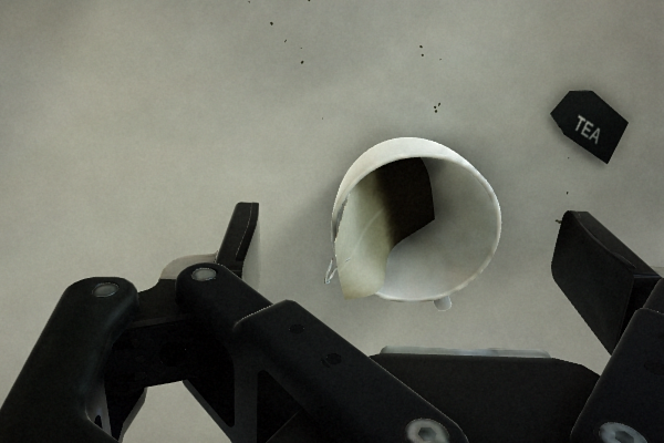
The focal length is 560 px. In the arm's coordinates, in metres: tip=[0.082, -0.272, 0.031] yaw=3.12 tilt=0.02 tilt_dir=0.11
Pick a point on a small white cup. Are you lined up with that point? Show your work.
Small white cup: pixel (452, 240)
Spot straight below the gripper: (383, 154)
Offset right in the picture ≈ 0.030 m
Offset up in the picture ≈ -0.034 m
Picture right, in the arm's axes = (cos(yaw), sin(yaw)) = (cos(3.12), sin(3.12)) = (-1.000, 0.022)
Picture up, in the arm's axes = (-sin(yaw), cos(yaw)) = (-0.022, -1.000)
Move = offset right × picture right + offset up × picture up = 0.030 × (-1.000, 0.022) + (-0.034) × (-0.022, -1.000) = (-0.029, 0.035) m
New position = tip + move = (0.082, -0.272) + (-0.029, 0.035) = (0.053, -0.237) m
Length of the move = √((-0.029)² + 0.035²) = 0.045 m
Lined up (within 0.02 m)? 0.045 ≥ 0.02, so no
